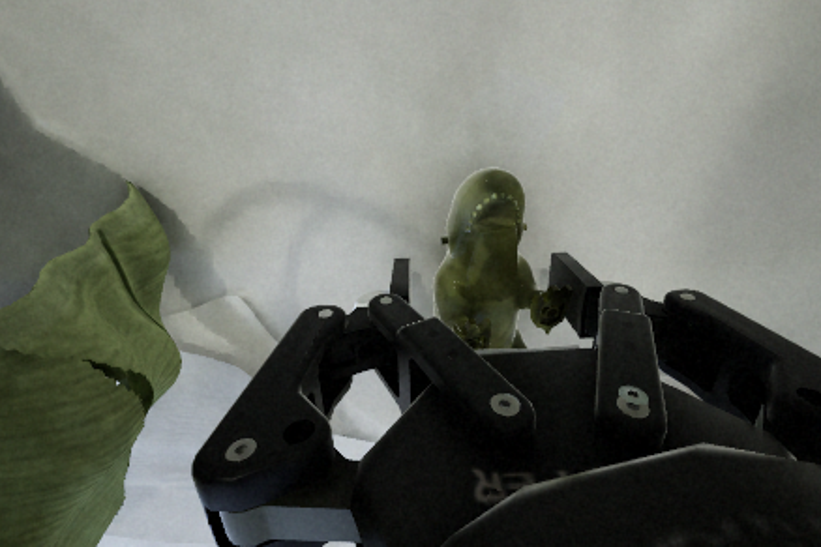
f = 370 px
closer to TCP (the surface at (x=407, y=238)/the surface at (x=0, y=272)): the surface at (x=407, y=238)
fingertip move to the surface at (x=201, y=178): left 11.9 cm, up 4.3 cm, forward 0.7 cm
